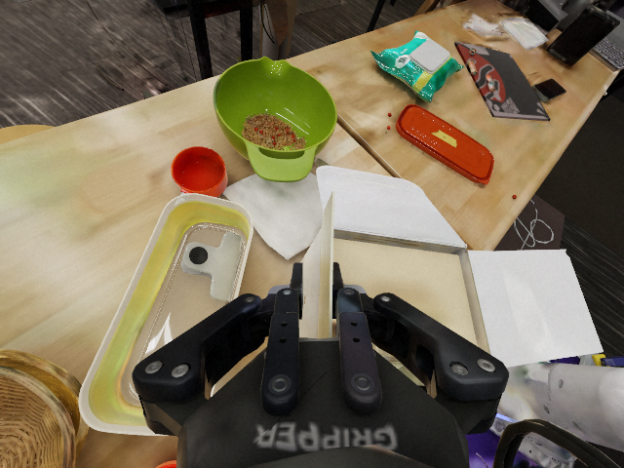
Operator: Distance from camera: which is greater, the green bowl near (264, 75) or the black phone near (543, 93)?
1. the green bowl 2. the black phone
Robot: 2.
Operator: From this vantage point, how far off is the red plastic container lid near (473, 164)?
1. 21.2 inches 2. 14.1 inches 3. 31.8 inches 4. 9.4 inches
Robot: 1.
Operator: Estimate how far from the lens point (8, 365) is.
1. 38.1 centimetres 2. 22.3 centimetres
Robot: 2.
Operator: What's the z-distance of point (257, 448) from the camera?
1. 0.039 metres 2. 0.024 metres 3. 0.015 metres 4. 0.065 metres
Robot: 4.
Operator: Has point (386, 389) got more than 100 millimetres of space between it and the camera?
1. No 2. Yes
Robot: 1.
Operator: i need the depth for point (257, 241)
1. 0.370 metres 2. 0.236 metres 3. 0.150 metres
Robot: 1.
